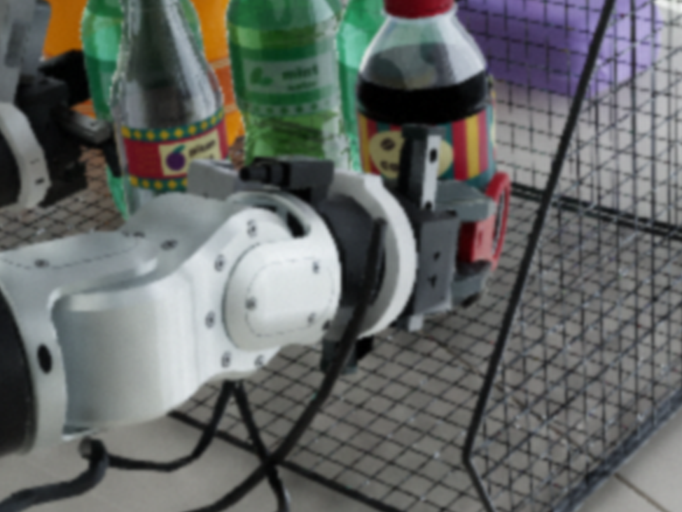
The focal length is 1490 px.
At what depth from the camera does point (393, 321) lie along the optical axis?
1.851 feet

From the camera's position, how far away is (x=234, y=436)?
2.177ft

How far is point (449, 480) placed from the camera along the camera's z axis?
0.623 meters

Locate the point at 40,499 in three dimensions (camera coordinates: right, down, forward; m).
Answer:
(-0.088, 0.071, 0.436)

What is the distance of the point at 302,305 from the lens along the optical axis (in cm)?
49.4

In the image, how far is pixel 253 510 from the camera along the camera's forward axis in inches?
24.17

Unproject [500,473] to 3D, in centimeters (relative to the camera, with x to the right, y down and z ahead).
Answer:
(6.8, 9.2, 62.5)

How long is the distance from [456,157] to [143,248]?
0.839 feet

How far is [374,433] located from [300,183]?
16.7cm

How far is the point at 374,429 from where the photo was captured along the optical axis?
0.661 metres

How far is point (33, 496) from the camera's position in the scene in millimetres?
434

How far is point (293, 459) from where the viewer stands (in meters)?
0.644

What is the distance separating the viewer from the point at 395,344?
27.93 inches

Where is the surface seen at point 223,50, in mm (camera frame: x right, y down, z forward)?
(-70, -122, 893)

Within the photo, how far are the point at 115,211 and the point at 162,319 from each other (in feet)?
1.470
